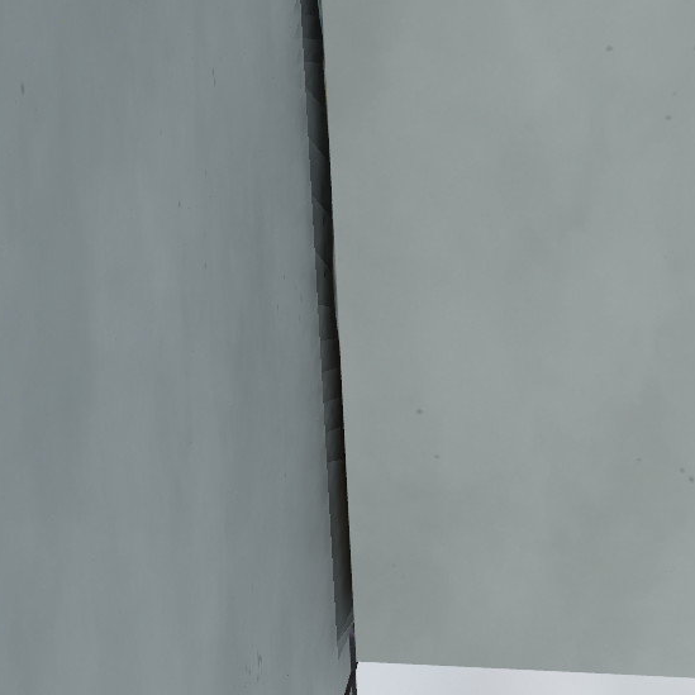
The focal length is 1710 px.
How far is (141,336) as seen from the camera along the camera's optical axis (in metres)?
1.522

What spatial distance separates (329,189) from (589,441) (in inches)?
20.09

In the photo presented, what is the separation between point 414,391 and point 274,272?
0.399 metres

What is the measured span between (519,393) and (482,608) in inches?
13.91

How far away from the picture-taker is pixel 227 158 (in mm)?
1831

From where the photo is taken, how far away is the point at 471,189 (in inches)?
89.43

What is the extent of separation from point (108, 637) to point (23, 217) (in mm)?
403

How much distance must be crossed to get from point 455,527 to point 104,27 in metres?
1.241

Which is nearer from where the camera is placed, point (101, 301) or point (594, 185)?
point (101, 301)

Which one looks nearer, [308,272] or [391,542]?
[308,272]

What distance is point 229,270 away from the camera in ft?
6.074

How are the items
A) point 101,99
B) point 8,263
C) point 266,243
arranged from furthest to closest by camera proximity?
point 266,243 > point 101,99 > point 8,263

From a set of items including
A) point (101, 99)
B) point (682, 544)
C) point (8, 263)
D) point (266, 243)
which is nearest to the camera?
point (8, 263)

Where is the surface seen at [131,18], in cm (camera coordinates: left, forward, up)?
(18.7, 147.6, 28.4)

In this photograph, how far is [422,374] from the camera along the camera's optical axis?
2.386m

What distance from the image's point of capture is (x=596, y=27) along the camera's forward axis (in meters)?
2.163

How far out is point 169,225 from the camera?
5.272 ft

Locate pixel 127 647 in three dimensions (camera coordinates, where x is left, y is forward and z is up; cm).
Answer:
(19.3, 149.6, -26.3)

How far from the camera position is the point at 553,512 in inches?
95.88

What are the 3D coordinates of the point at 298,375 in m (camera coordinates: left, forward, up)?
(0.065, 2.240, -0.037)

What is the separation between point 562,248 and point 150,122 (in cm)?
88.1

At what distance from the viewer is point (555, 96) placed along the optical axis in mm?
2206

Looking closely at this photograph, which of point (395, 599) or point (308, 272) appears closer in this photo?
point (308, 272)
